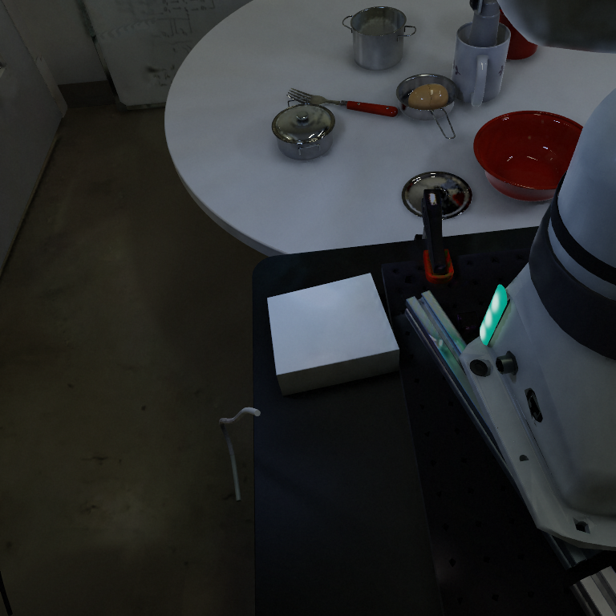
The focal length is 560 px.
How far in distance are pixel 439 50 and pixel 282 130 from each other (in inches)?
14.85

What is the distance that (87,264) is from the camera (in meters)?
1.819

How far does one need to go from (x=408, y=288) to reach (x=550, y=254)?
221 mm

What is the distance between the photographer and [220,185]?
2.869 ft

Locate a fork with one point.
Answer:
(370,108)

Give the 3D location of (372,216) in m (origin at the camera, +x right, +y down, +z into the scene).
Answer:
(0.092, -0.130, 0.804)

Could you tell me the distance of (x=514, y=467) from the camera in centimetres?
40.9

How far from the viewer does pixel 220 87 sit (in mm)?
1028

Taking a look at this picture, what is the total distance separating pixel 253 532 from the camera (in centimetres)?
128.4

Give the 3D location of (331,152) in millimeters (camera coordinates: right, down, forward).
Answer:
(37, -245, 894)

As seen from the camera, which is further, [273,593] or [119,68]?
[119,68]

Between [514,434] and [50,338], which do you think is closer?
[514,434]

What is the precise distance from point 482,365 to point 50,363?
1452 mm

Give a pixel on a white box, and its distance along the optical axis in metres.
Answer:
(354, 327), 0.515 metres

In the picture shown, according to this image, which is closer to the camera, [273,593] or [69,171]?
[273,593]

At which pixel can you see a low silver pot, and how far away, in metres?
(304, 152), 0.871 metres

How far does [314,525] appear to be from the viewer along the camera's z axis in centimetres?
45.8

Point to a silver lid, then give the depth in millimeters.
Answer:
(302, 122), 867 millimeters

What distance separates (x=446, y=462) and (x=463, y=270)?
20.3cm

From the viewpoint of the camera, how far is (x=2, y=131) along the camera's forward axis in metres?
1.888

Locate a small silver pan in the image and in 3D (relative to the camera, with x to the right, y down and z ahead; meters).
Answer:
[411,83], at (0.175, -0.378, 0.949)

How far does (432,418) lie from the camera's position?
0.488 meters

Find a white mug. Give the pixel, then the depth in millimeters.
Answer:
(476, 87), 864 millimeters
